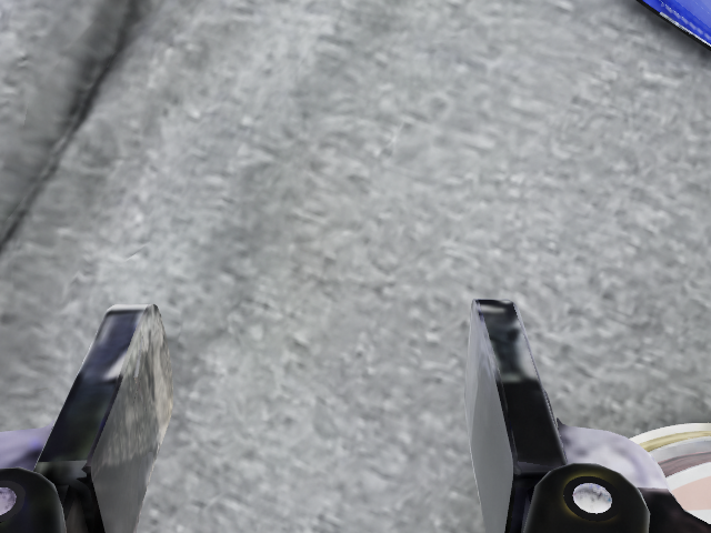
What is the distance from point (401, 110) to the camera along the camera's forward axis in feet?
0.771

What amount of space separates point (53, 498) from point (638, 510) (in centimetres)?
6.2

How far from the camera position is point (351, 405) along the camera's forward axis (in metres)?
0.228

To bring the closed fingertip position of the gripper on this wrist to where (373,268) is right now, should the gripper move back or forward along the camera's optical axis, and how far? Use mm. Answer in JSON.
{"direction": "forward", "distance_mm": 96}

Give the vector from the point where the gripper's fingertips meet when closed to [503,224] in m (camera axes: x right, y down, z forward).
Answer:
(0.047, -0.025, 0.095)

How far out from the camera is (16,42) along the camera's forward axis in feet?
0.718

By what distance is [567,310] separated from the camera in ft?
0.746

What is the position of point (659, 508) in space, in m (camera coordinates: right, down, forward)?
(0.034, 0.027, 0.094)

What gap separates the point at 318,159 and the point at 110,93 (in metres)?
0.061

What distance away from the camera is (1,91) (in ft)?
0.717

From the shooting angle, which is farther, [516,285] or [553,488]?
[516,285]

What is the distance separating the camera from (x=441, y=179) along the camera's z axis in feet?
0.761

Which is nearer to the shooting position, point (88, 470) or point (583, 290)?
point (88, 470)

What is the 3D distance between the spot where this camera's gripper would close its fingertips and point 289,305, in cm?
9.8

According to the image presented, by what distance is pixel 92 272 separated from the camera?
23.5cm

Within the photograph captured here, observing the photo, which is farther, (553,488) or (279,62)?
(279,62)

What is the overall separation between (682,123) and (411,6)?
83 millimetres

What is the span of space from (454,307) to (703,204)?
74 mm

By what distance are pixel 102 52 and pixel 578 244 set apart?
14.2 cm

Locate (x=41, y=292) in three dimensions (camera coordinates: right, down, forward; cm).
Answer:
(-8.8, 0.7, 23.4)

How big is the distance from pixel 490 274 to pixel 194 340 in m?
0.084

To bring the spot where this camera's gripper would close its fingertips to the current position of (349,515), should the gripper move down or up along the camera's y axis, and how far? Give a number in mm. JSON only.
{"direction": "down", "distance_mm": 54}

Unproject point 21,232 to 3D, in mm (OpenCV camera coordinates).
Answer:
(-93, -9, 231)

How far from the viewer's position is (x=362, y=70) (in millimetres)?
234

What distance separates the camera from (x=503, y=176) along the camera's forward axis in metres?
0.231
